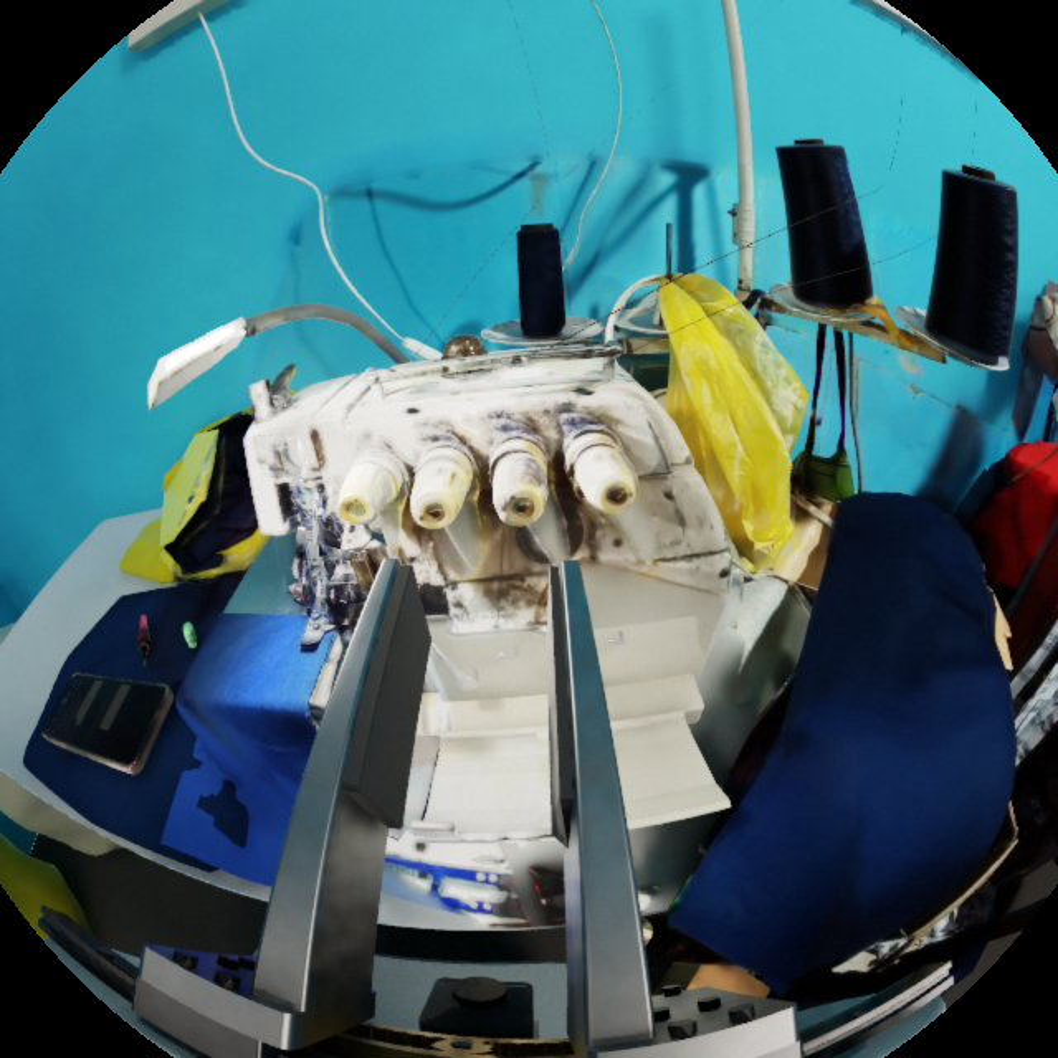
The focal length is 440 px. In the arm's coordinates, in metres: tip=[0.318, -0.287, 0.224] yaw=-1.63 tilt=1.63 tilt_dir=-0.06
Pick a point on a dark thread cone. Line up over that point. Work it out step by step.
Dark thread cone: pixel (827, 176)
Going straight down, the gripper lands at: (528, 799)
Error right in the image ≈ 0.262 m
Error up in the image ≈ 0.262 m
Image right, in the arm's axes = (cos(yaw), sin(yaw)) = (cos(-1.63), sin(-1.63)) = (-0.059, -0.998)
Image up, in the arm's axes = (-sin(yaw), cos(yaw)) = (0.998, -0.059)
Move = error right * image right + error up * image up = 0.262 * (-0.059, -0.998) + 0.262 * (0.998, -0.059) = (0.246, -0.277) m
Goal = tip + move = (0.318, -0.287) + (0.246, -0.277) = (0.564, -0.564) m
Length of the move = sqrt(0.246^2 + (-0.277)^2) = 0.370 m
Already lined up (within 0.02 m)? 0.370 >= 0.02, so no
